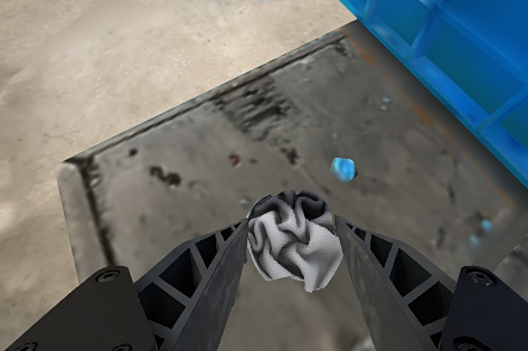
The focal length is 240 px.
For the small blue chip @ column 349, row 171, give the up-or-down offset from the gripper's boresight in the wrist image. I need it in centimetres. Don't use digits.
up by two centimetres

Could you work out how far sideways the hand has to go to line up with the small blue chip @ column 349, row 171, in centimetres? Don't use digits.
right by four centimetres

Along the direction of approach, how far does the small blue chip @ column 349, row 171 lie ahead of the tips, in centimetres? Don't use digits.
four centimetres

